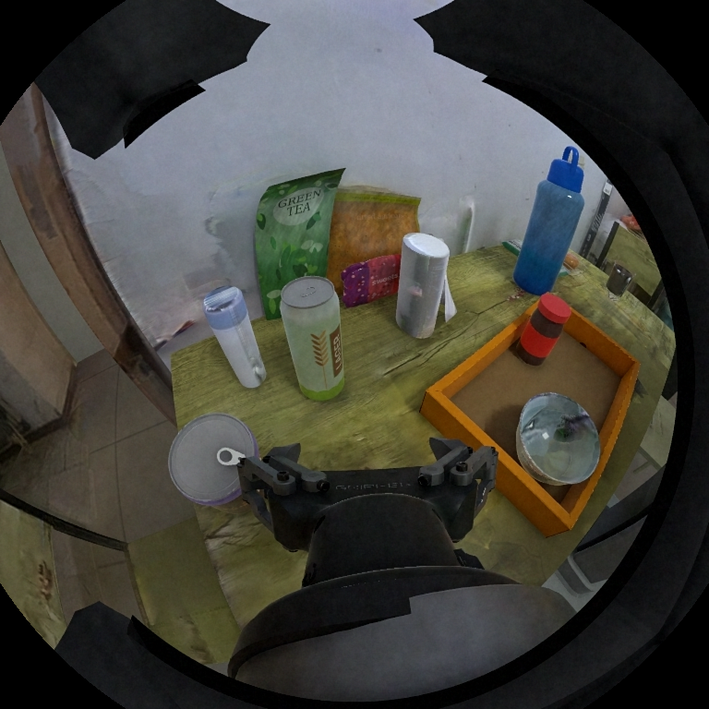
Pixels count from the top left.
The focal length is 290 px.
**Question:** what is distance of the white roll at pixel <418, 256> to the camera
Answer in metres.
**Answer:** Maybe 0.368 m.

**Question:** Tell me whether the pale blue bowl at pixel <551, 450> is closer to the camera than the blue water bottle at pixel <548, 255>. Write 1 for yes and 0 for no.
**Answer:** 1

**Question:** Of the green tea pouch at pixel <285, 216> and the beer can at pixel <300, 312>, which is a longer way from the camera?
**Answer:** The green tea pouch, I'd say.

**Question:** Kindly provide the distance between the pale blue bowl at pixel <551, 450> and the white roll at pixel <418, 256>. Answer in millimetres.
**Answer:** About 320 mm, straight-line.

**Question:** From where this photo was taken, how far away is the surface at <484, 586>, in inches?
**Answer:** Its depth is about 1.2 in.

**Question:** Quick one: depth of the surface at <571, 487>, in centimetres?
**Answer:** Looks like 27.7 cm.

